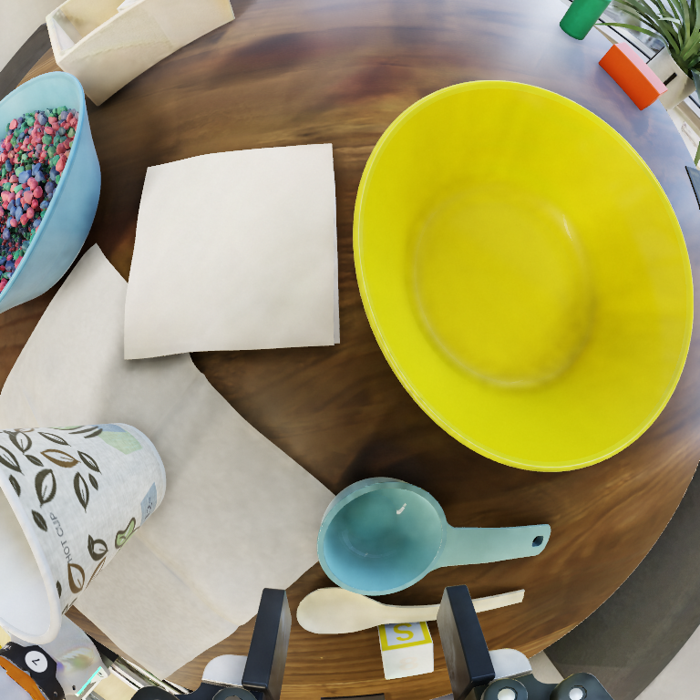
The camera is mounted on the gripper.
Q1. Estimate depth: the blue bowl at (45, 266). In centimetres, please.
A1. It's 14.1 cm away.

Q2. Estimate depth: the cream spoon at (349, 618). In centimetres, please.
A2. It's 17.3 cm away.

Q3. Estimate depth: the teal scoop at (387, 516). In centimetres, please.
A3. It's 17.8 cm away.

